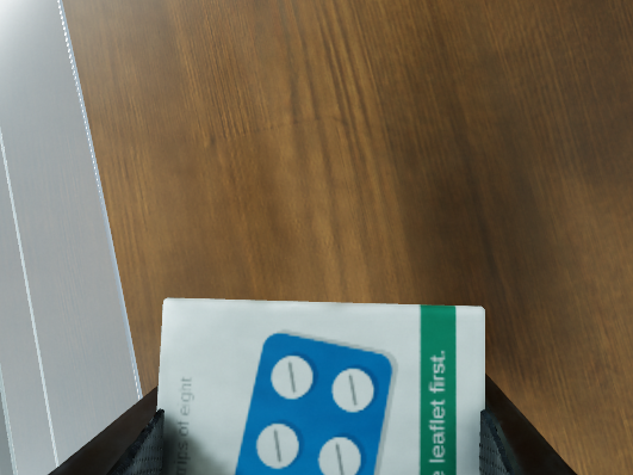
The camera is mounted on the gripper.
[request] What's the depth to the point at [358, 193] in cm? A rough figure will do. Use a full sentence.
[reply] The camera sees the point at [358, 193] at a depth of 21 cm.
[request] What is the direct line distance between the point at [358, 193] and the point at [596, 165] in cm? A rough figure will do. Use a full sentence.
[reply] From the point at [358, 193] to the point at [596, 165] it is 9 cm.
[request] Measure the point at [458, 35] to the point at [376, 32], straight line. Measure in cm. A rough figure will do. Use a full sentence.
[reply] The actual distance between the point at [458, 35] and the point at [376, 32] is close to 3 cm.
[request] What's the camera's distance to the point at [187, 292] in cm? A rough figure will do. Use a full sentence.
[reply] The estimated depth of the point at [187, 292] from the camera is 22 cm.
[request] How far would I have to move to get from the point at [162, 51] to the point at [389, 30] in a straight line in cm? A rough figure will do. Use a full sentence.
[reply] Measured point to point, the point at [162, 51] and the point at [389, 30] are 10 cm apart.
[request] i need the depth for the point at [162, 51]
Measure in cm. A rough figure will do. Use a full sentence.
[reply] The point at [162, 51] sits 23 cm from the camera.
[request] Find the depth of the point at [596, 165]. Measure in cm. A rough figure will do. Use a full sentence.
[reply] The point at [596, 165] sits 20 cm from the camera.
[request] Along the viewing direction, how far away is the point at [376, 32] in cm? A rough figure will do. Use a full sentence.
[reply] In this image, the depth of the point at [376, 32] is roughly 22 cm.
